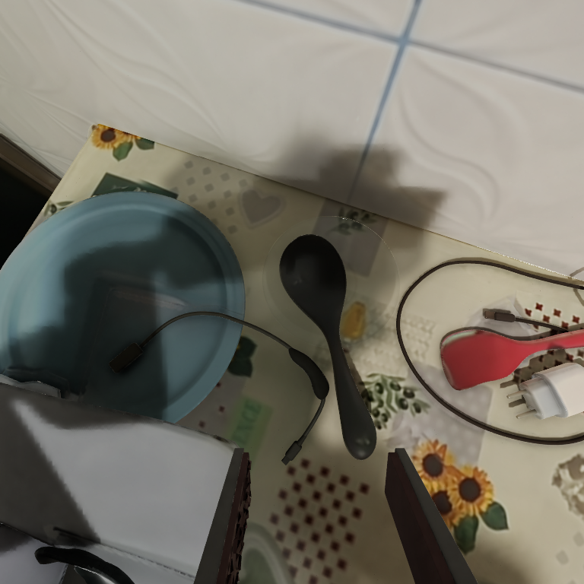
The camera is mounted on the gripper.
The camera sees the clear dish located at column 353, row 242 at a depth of 12.9 inches.
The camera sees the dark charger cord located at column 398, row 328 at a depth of 12.3 inches.
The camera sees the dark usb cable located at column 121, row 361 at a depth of 11.7 inches.
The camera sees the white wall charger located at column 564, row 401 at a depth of 10.9 inches.
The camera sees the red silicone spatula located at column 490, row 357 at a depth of 11.8 inches.
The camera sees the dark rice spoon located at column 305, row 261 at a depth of 12.6 inches.
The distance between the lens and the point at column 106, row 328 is 12.3 inches.
